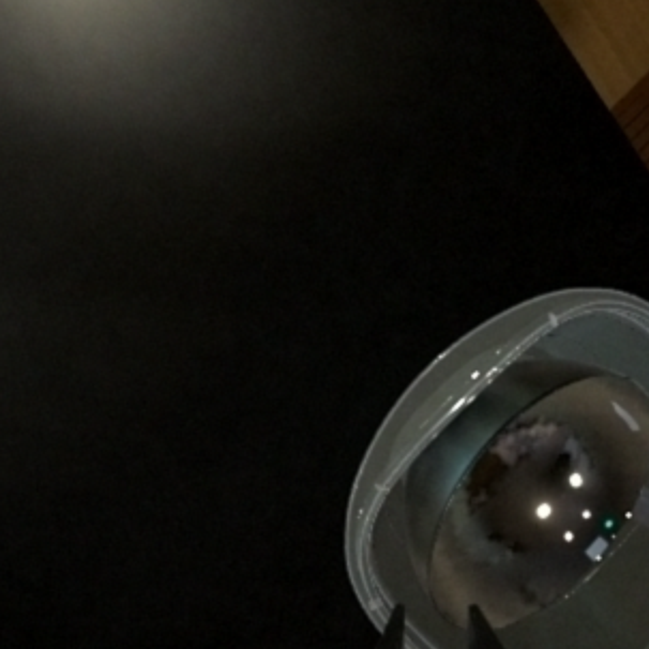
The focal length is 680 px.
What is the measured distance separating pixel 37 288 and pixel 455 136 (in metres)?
0.189

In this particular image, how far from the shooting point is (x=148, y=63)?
0.930 ft

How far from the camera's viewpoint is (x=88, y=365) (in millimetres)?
301

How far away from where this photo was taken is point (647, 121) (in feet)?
3.496

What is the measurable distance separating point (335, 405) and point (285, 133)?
0.404ft

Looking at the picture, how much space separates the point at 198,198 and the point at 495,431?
157 millimetres

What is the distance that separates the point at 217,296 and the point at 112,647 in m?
0.166

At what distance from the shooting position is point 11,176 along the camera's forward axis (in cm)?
28.5

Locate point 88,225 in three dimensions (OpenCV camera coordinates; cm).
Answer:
(-9.5, -4.0, 29.1)

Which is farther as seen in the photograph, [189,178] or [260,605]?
[260,605]

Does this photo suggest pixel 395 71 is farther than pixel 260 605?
No

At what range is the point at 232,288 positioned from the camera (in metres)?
0.303

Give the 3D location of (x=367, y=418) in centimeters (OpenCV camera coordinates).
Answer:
(2.1, 4.4, 32.0)

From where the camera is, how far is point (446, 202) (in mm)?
308

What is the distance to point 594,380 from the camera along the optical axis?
290mm

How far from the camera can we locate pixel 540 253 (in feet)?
1.043

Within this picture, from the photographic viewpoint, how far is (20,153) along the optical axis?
284 mm

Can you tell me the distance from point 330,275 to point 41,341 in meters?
0.122

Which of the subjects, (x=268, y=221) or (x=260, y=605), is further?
(x=260, y=605)

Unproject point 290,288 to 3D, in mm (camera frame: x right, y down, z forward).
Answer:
(-14, -16, 306)

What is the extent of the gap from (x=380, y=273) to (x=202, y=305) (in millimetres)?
79
